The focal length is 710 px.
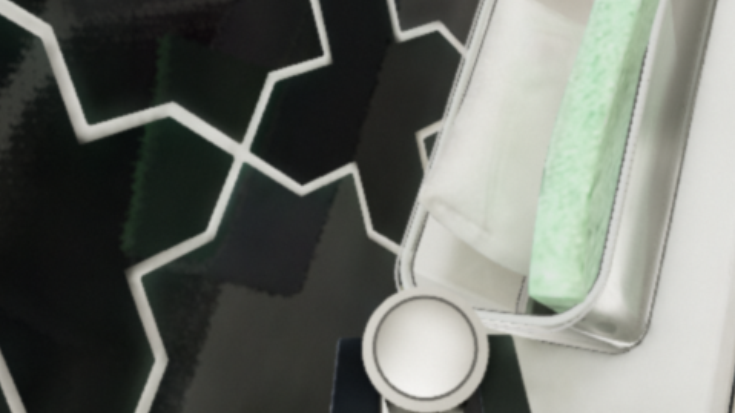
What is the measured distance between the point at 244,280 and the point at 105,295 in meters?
0.052

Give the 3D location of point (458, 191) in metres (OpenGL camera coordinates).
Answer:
(0.031, 0.005, -0.242)

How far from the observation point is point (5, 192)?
0.648 feet

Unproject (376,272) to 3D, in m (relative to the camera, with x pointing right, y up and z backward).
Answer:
(0.004, -0.029, -0.305)

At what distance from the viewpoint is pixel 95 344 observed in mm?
217

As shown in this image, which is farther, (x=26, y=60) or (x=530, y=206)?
(x=530, y=206)

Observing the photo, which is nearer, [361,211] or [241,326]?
[241,326]

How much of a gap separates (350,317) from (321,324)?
0.054ft

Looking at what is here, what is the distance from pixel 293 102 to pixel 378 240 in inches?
2.87

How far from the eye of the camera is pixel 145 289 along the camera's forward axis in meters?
0.228

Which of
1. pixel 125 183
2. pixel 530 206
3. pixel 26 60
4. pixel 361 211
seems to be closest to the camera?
pixel 26 60

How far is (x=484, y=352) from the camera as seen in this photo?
103 millimetres

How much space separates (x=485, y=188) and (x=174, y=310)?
0.113 meters

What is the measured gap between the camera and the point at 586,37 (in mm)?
198

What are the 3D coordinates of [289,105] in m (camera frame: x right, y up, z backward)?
(-0.030, 0.038, -0.268)

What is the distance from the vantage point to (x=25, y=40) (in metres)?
0.200

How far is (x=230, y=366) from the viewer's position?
252 mm

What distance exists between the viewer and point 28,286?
202mm

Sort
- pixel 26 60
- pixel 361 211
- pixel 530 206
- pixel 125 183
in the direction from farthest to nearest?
pixel 361 211 > pixel 530 206 > pixel 125 183 > pixel 26 60

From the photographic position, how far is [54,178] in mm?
207

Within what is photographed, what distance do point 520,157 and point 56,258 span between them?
0.508 feet

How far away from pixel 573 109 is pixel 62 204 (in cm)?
14.9

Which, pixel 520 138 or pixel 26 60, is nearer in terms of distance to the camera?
pixel 26 60
